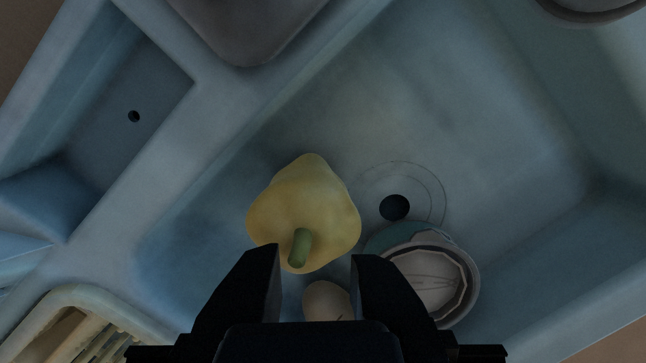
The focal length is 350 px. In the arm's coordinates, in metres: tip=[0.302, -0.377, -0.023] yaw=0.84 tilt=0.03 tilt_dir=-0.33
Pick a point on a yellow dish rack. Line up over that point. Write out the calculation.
Yellow dish rack: pixel (89, 313)
Where the gripper would land: (318, 251)
Offset right in the image ≈ -0.106 m
Offset up in the image ≈ -0.036 m
Image right, in the arm's axes = (cos(yaw), sin(yaw)) = (cos(0.84), sin(0.84)) = (0.667, 0.745)
Image up, in the arm's axes = (-sin(yaw), cos(yaw)) = (-0.745, 0.667)
Move = offset right * image right + offset up * image up = -0.106 * (0.667, 0.745) + (-0.036) * (-0.745, 0.667) = (-0.044, -0.103) m
Target = tip + move = (0.302, -0.377) + (-0.044, -0.103) = (0.258, -0.480) m
Length of the move = sqrt((-0.044)^2 + (-0.103)^2) = 0.112 m
Lined up to begin with (within 0.02 m)? 0.112 >= 0.02, so no
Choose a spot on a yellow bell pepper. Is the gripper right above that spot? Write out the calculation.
Yellow bell pepper: pixel (308, 189)
Where the gripper would land: (318, 251)
Offset right in the image ≈ -0.004 m
Offset up in the image ≈ 0.025 m
Image right, in the arm's axes = (cos(yaw), sin(yaw)) = (cos(0.84), sin(0.84)) = (0.667, 0.745)
Image up, in the arm's axes = (-sin(yaw), cos(yaw)) = (-0.745, 0.667)
Move = offset right * image right + offset up * image up = -0.004 * (0.667, 0.745) + 0.025 * (-0.745, 0.667) = (-0.021, 0.014) m
Target = tip + move = (0.302, -0.377) + (-0.021, 0.014) = (0.281, -0.363) m
Length of the move = sqrt((-0.021)^2 + 0.014^2) = 0.025 m
Lined up (within 0.02 m)? 0.025 >= 0.02, so no
